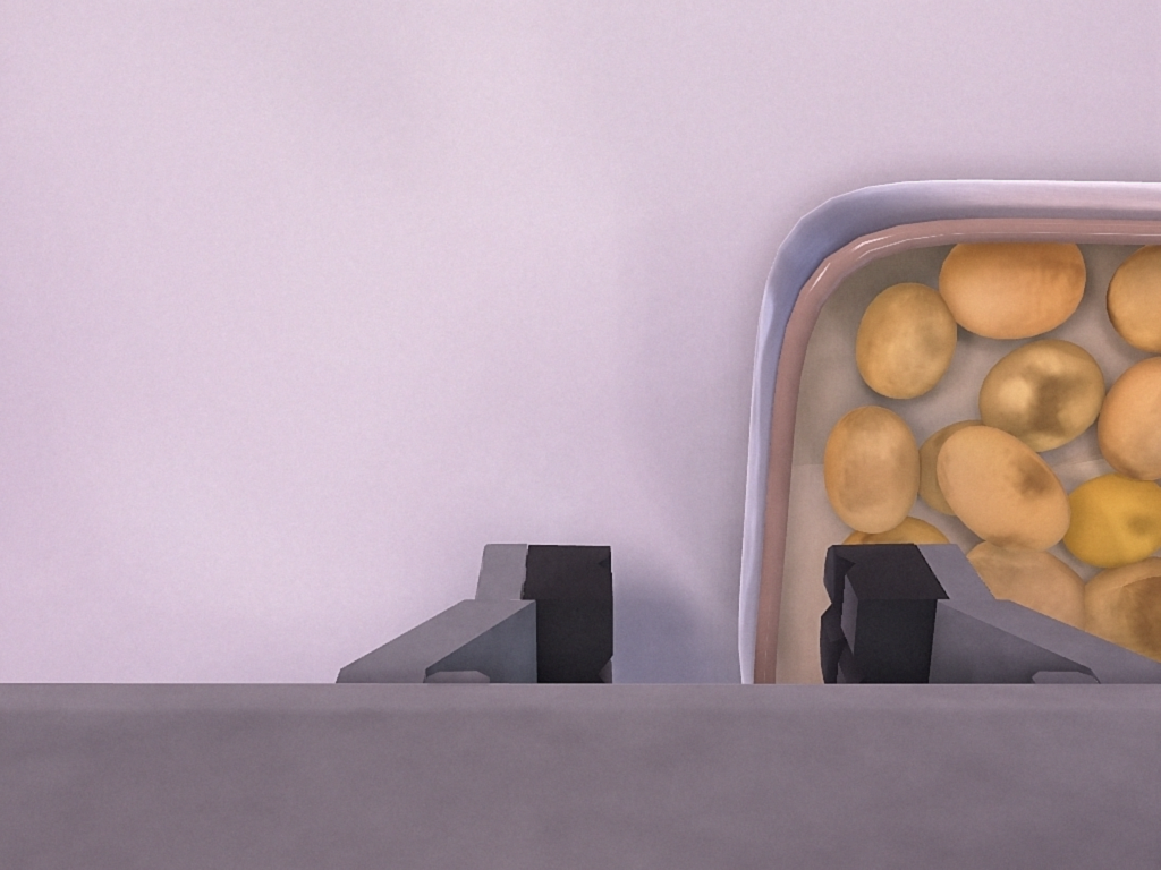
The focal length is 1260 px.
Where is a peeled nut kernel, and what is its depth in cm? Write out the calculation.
Location: (864, 495)
Opposite edges: (871, 405), (871, 533)
Size in pixels = 533 − 405 = 128 px
Physical size ≈ 1.9 cm
Depth = focal length × physical size ÷ size in pixels = 1260 × 1.9 ÷ 128 = 18.7 cm
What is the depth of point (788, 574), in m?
0.203
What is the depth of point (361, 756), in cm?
8.8
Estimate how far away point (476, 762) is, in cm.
8.7
